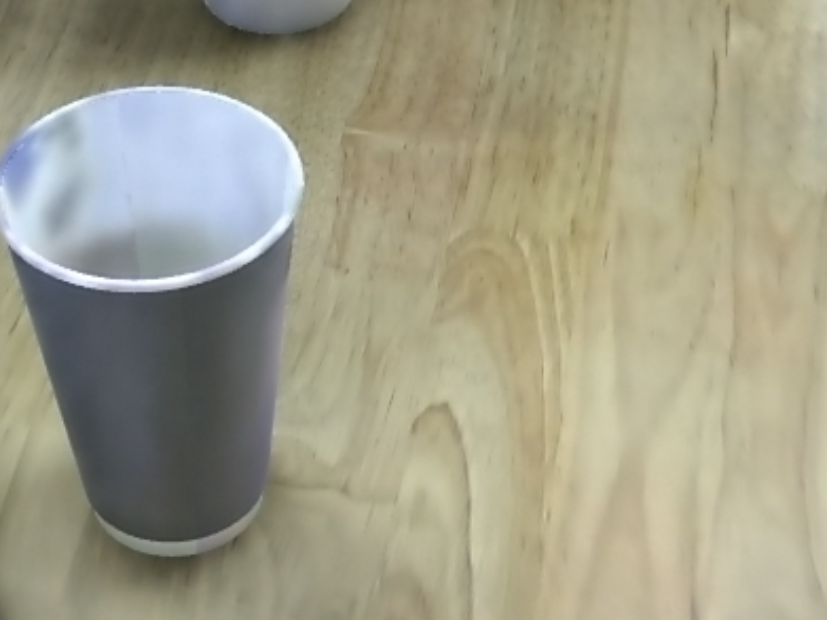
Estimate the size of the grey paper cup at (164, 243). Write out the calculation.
True size ≈ 14.6 cm
Opposite edges: (114, 91), (255, 515)
Size in the image = √((255 - 114)² + (515 - 91)²) = 447 px
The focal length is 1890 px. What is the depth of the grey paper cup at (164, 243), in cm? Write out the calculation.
Depth = focal length · true size / size in the image = 1890 · 14.6 / 447 = 61.7 cm
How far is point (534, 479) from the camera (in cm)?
64.5
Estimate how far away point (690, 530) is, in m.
0.627
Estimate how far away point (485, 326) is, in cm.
69.7
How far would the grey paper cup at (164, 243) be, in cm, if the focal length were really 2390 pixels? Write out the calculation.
Depth = focal length · true size / size in the image = 2390 · 14.6 / 447 = 78.1 cm
